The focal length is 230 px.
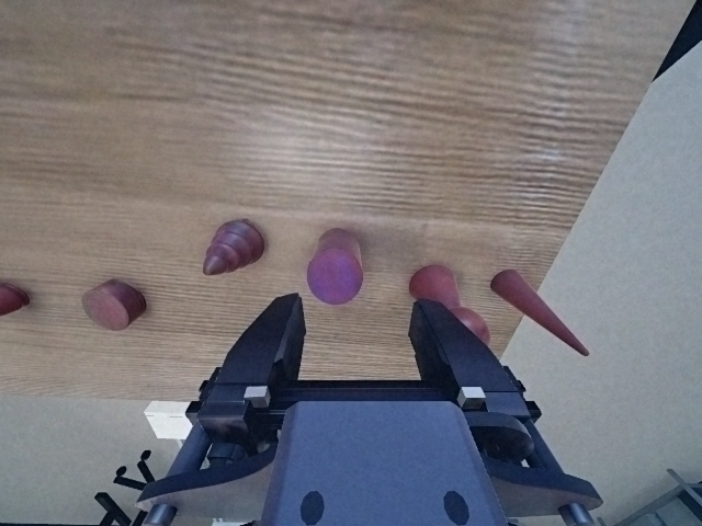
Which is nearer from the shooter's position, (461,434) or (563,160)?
(461,434)

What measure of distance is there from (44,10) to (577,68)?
28.7cm

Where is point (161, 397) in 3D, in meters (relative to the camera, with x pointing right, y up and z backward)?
(-0.214, -0.152, -0.257)

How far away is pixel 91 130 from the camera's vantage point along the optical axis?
141mm

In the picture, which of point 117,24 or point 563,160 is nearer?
point 117,24

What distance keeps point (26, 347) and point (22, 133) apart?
21.4cm

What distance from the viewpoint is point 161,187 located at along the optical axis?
156 mm

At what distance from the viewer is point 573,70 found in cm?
13.0

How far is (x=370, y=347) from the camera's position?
22.6cm

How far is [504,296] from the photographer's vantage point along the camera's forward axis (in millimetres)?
180

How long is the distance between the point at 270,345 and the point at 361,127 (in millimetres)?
134

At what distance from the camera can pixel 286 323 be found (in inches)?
3.25

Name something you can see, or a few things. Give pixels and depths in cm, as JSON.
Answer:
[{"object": "dark red ridged cone", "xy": [239, 246], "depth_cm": 14.9}, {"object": "tall red cylinder", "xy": [341, 286], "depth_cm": 14.7}, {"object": "slim pointed red cone", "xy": [505, 281], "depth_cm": 18.1}, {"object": "short maroon cylinder", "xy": [122, 310], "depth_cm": 18.0}]

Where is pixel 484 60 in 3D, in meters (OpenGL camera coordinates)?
(0.075, 0.113, -0.127)

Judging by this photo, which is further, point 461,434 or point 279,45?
point 279,45

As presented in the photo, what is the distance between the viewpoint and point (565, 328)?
0.14 meters

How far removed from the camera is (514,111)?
13.8cm

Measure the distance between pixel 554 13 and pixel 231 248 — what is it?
219 mm
